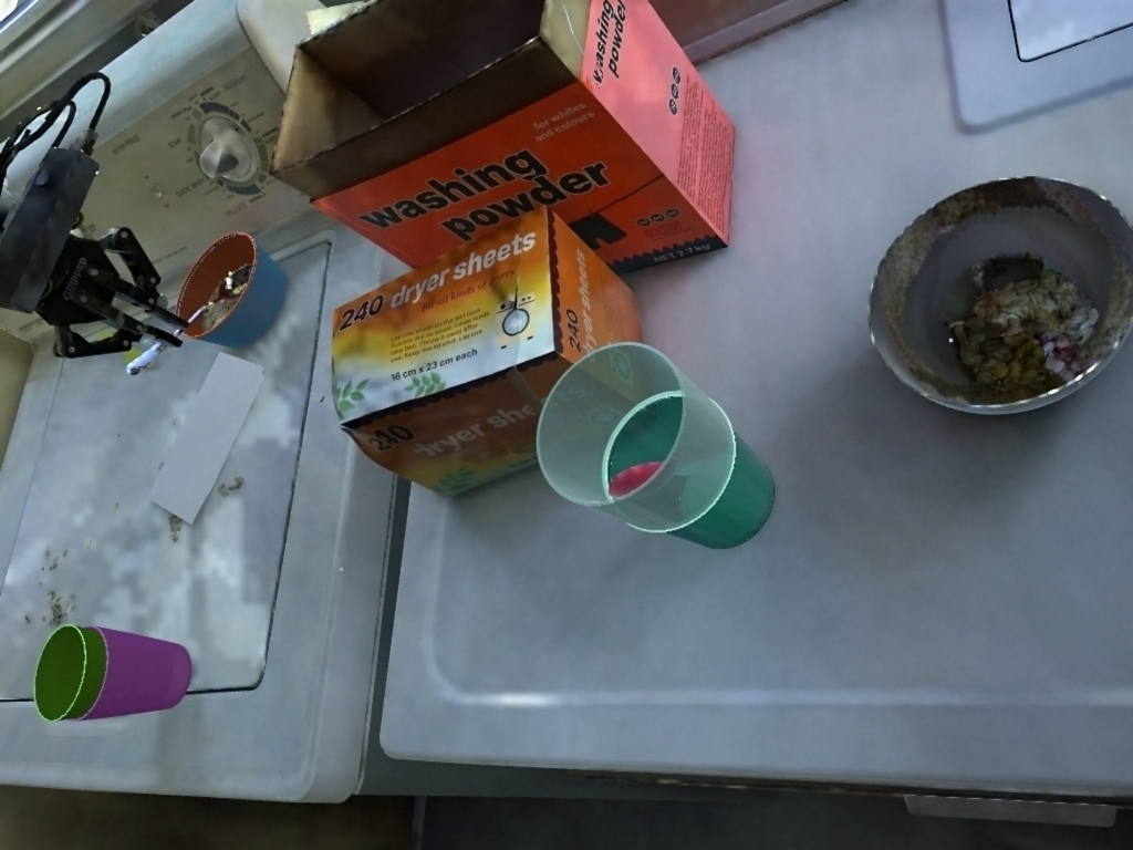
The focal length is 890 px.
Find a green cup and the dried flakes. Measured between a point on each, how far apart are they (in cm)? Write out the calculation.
Green cup: pixel (727, 500), depth: about 47.4 cm
Dried flakes: pixel (1068, 300), depth: about 46.2 cm
Difference in the image plane: about 20.4 cm
Depth difference = 47.4 - 46.2 = 1.2 cm
Total distance = sqrt(difference in the image plane^2 + depth difference^2) = sqrt(20.4^2 + 1.2^2) = 20.4 cm
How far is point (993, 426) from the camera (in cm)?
47.0
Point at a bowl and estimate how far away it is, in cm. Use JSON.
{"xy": [948, 268], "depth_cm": 49.0}
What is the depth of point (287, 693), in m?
0.71
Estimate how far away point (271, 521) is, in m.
0.80
